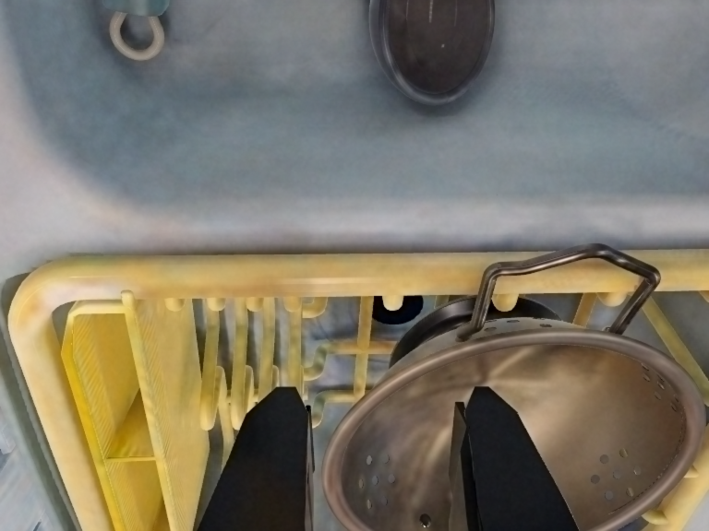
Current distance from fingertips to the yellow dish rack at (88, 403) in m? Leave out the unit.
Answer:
0.075
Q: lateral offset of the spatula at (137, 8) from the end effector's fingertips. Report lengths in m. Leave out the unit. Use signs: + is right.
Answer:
-0.054
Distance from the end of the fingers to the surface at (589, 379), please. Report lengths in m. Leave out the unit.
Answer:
0.092
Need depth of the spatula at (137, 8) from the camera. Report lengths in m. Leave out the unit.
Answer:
0.143
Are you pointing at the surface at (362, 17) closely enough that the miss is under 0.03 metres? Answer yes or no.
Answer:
No
